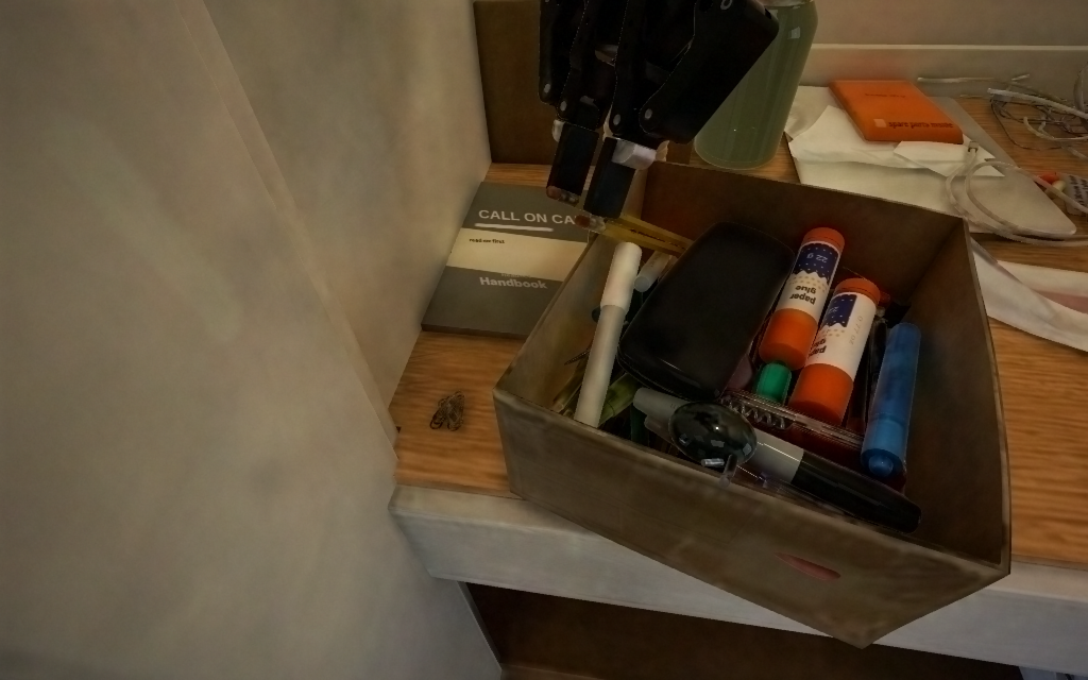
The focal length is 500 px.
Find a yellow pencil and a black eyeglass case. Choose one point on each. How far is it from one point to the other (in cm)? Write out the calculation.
Yellow pencil: at (607, 230), depth ≈ 28.3 cm
Black eyeglass case: at (733, 292), depth ≈ 29.1 cm
Difference across the image ≈ 8.3 cm
Depth difference = 29.1 − 28.3 = 0.8 cm
Distance = √(difference across the image² + depth difference²) = √(8.3² + 0.8²) = 8.3 cm
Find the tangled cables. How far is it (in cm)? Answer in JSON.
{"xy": [1002, 96], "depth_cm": 59.7}
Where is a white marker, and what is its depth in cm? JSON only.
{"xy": [600, 375], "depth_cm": 26.2}
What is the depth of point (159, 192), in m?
0.14
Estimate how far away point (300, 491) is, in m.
0.22
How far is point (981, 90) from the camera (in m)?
0.63
